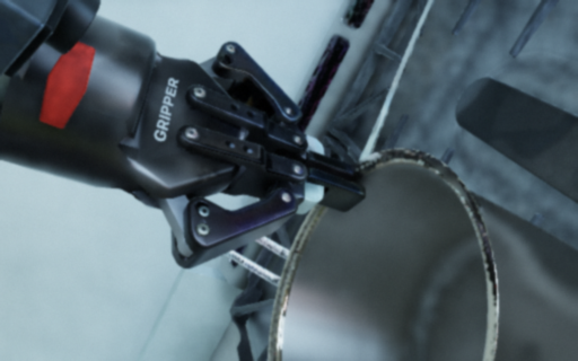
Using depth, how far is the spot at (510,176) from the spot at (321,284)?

~7.5 inches

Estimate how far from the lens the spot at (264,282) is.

Somewhere near 25.3 inches.

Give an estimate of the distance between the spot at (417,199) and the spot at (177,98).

approx 5.6 inches

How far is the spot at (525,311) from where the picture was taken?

6.9 inches, roughly.

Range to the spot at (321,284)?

Roughly 12.0 inches from the viewpoint.

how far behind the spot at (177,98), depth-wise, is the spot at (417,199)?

I'd say 1.7 inches.

